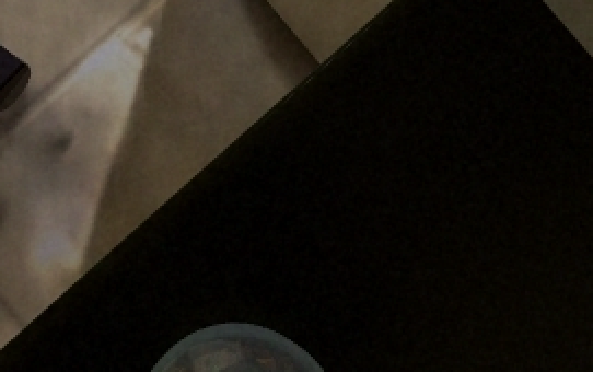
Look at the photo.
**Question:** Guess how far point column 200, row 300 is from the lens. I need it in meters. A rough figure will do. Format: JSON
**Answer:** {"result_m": 0.18}

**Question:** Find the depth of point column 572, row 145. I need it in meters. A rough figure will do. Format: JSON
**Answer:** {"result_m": 0.19}

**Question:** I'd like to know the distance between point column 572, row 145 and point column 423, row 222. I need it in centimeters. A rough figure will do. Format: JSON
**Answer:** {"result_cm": 4}

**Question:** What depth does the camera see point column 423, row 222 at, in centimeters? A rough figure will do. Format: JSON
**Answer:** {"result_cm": 19}

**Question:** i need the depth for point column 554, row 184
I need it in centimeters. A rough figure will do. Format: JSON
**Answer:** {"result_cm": 19}

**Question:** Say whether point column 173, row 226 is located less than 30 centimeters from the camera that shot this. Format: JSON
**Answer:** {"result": true}

